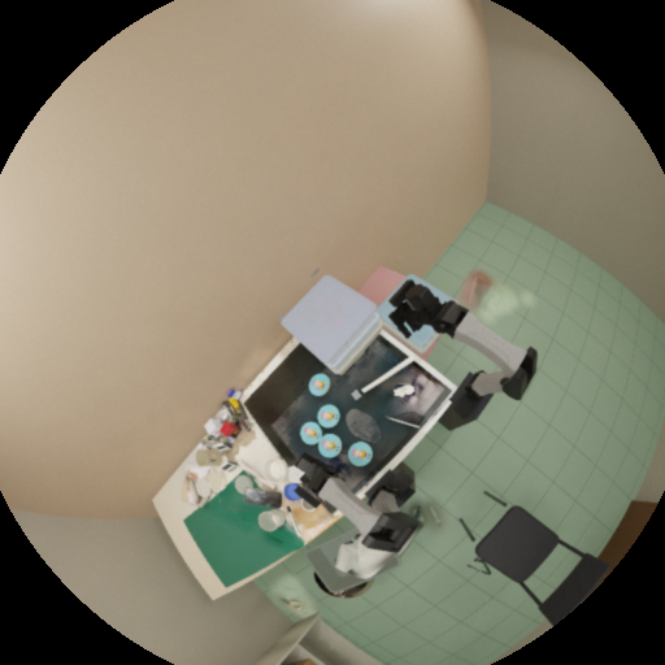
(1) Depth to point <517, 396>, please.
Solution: about 50.0 cm
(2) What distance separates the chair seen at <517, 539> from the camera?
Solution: about 71.3 cm
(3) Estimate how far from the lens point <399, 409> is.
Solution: about 94.1 cm
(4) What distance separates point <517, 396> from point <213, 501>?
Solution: about 137.3 cm
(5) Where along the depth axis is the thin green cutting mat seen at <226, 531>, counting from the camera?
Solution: about 90.6 cm
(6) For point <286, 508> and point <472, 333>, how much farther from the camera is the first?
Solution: about 36.1 cm
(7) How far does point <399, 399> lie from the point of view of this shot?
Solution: about 95.8 cm
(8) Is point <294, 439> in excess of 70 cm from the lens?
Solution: yes
